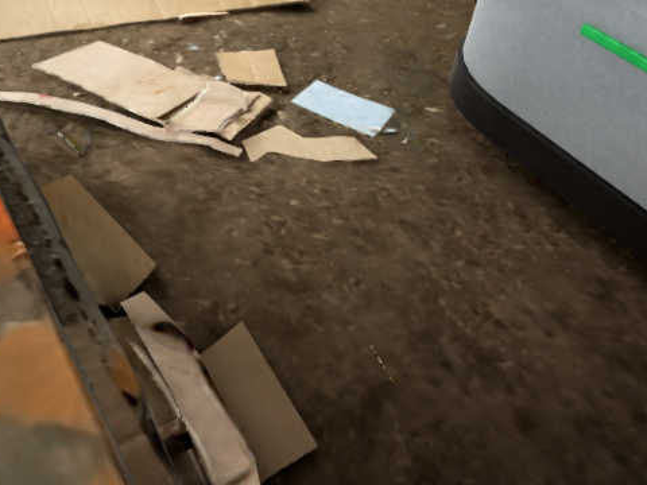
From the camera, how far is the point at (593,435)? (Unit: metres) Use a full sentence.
The point at (593,435) has a depth from the camera of 0.514m.
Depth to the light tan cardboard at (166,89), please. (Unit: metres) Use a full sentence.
Relative to the camera, the light tan cardboard at (166,89) sits at a depth of 0.783m.
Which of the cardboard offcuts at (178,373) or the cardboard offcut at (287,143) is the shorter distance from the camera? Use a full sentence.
Of the cardboard offcuts at (178,373) and the cardboard offcut at (287,143), the shallower in depth is the cardboard offcuts.
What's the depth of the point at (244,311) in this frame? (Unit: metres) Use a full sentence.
Relative to the camera, the point at (244,311) sits at a depth of 0.534m.
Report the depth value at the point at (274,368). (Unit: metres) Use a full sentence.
Seen from the camera, the point at (274,368) lies at a depth of 0.497m.
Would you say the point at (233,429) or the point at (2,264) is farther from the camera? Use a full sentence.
Depth comparison of the point at (233,429) and the point at (2,264): the farther is the point at (233,429).
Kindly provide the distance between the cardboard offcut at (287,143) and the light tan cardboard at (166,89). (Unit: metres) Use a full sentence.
The segment joining the cardboard offcut at (287,143) and the light tan cardboard at (166,89) has a length of 0.173m.
